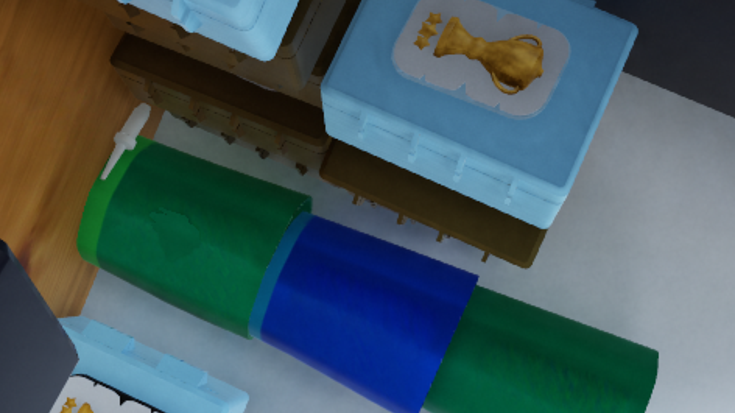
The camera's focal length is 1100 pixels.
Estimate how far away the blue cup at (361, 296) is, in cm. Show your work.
Physical span ~ 8.5 cm
Edges: (327, 376), (386, 241)
Span in the image = sqrt((386 - 327)**2 + (376 - 241)**2) = 147 px
Depth = focal length * physical span / span in the image = 1100 * 8.5 / 147 = 63.6 cm
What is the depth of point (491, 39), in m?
0.486
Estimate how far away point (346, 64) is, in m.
0.487
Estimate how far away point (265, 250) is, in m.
0.610
